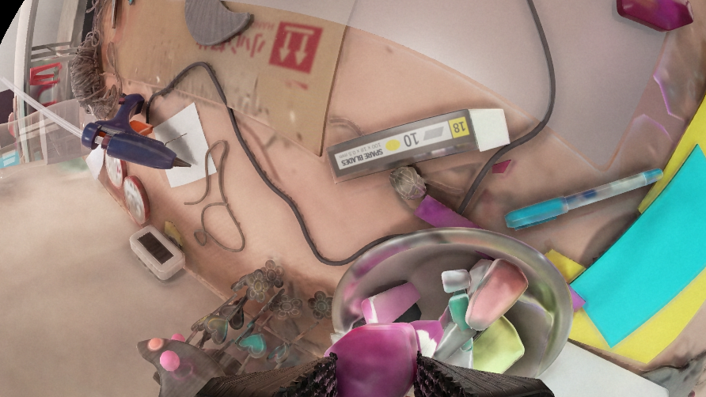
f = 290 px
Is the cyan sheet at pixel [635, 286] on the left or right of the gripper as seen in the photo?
right
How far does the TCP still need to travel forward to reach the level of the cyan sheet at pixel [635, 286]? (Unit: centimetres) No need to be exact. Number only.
4
